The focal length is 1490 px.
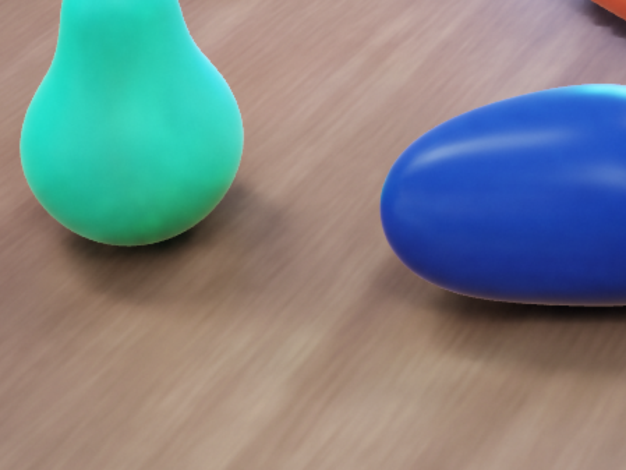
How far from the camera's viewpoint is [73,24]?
10.25 inches

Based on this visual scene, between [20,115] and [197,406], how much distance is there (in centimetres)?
11.2

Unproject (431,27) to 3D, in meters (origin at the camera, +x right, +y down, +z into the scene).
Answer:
(0.028, -0.049, 0.350)

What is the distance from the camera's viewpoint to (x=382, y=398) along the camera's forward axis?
24.2 cm

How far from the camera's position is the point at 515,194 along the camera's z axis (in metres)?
0.238

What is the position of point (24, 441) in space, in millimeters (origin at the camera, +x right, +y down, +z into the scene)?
(-47, 33, 242)

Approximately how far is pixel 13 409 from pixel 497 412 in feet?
0.263

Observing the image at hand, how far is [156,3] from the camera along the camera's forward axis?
0.259 m

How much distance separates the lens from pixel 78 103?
0.864 feet

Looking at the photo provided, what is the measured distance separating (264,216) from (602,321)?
7.2 cm

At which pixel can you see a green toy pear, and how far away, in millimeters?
(112, 145), 262 millimeters

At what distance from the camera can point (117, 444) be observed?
9.41 inches

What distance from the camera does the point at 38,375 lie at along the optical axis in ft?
0.837

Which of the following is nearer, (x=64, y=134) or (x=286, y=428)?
(x=286, y=428)

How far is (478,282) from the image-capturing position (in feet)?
0.805

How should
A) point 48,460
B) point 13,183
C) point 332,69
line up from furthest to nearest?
point 332,69
point 13,183
point 48,460

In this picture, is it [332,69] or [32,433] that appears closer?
[32,433]

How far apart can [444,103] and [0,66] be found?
107 mm
